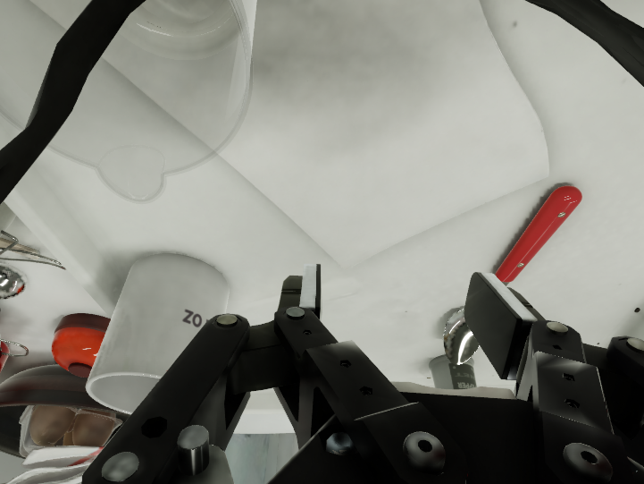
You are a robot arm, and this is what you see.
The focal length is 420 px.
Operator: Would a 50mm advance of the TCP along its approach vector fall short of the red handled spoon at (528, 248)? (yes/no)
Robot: yes
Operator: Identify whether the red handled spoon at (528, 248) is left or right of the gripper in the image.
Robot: right
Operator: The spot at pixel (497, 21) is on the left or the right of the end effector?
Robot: right
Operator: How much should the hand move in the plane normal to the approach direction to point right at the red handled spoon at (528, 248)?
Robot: right: 109mm, down: 24mm
